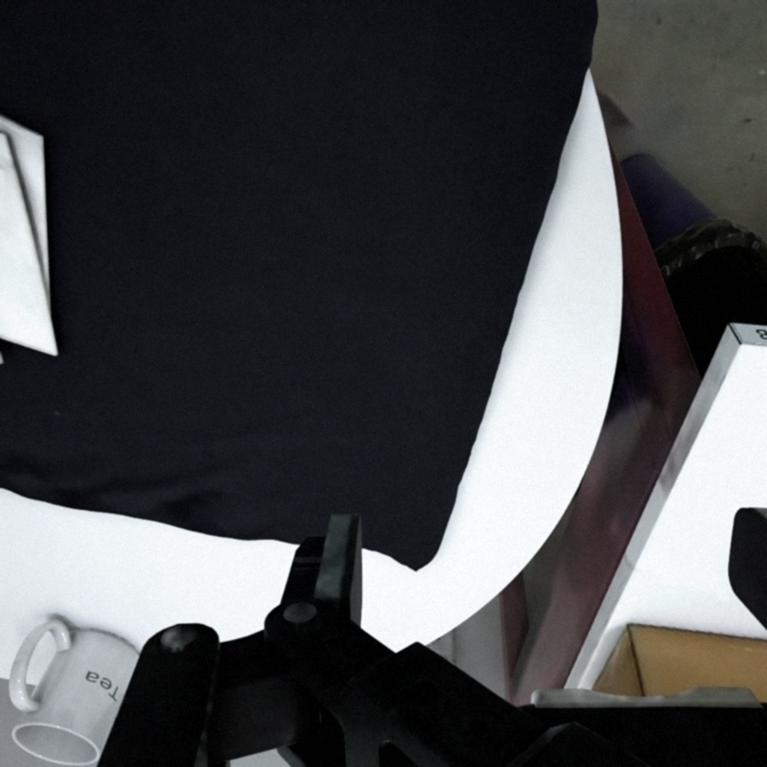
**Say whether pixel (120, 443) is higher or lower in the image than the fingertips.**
higher

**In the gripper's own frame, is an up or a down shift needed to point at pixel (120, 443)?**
down

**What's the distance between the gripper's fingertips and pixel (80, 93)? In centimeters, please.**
31.8

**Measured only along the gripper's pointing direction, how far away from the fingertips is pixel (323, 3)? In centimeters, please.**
18.4

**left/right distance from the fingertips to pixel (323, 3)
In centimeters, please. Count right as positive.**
-6.7

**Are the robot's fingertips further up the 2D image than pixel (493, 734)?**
yes

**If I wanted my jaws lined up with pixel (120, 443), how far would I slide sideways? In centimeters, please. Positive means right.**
-23.7

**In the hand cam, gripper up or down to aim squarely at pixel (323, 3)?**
up

